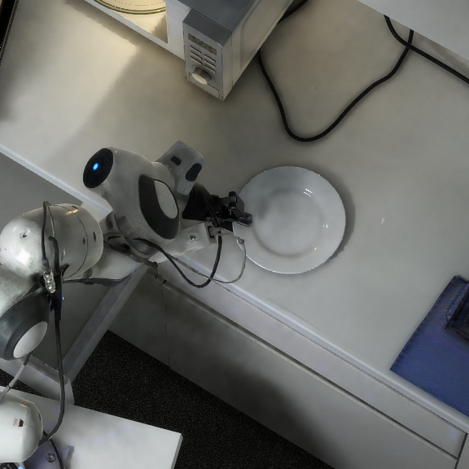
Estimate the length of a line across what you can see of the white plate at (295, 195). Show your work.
Actual size ~ 18.9 cm
Edge pixels: (278, 272), (302, 167)
Apparent size = sqrt((302 - 278)**2 + (272 - 167)**2) = 108 px
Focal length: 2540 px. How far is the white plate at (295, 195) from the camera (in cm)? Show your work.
Distance from the camera = focal length * actual size / apparent size = 2540 * 18.9 / 108 = 444.5 cm
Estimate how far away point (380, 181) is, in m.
4.27
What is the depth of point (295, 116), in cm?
431.5
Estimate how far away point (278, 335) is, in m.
4.33
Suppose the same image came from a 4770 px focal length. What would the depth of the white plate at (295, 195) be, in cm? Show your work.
Distance from the camera = focal length * actual size / apparent size = 4770 * 18.9 / 108 = 834.8 cm
